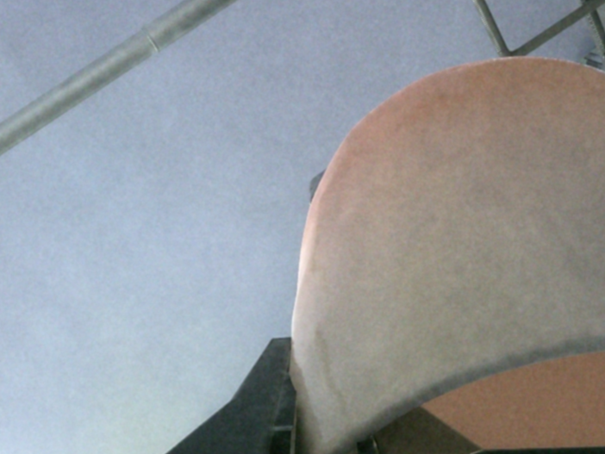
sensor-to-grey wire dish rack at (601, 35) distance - 0.399 m
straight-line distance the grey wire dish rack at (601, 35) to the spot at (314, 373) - 0.352 m
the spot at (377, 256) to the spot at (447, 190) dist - 0.014 m
